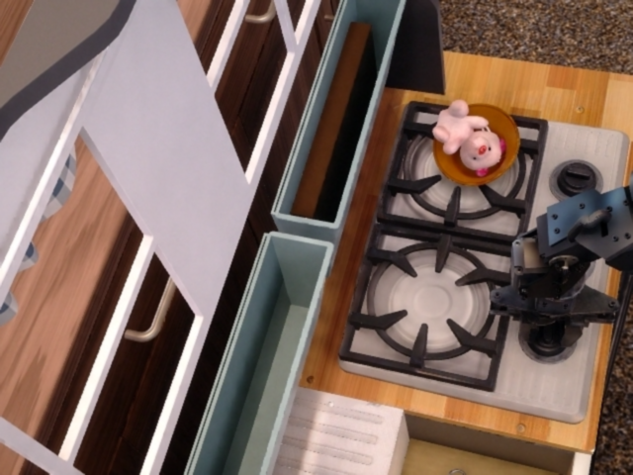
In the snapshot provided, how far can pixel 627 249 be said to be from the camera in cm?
60.9

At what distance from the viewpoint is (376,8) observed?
2.848 ft

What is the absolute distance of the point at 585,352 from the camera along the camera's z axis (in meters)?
0.820

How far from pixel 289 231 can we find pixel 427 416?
0.679 ft

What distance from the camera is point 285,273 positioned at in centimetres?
78.9

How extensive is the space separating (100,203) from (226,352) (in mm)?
188

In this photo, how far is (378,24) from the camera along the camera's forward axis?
34.84 inches

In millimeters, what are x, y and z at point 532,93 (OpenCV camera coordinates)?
(217, -145, 964)

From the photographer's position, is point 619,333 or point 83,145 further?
point 619,333

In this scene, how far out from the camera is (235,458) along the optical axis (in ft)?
2.496

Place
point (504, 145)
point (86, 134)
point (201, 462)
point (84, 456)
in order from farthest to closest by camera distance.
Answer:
1. point (504, 145)
2. point (84, 456)
3. point (201, 462)
4. point (86, 134)

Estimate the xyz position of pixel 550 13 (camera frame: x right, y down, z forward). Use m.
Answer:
(0.407, -0.389, 1.666)

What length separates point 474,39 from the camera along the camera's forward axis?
1.663 m

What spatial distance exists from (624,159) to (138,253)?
0.545m

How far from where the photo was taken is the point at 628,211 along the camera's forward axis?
61.4 centimetres

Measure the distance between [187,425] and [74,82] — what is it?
2.258ft

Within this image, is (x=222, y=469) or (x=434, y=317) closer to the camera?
(x=222, y=469)

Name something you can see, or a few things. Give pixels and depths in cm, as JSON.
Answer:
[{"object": "pink stuffed pig", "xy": [461, 133], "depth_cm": 87.5}]
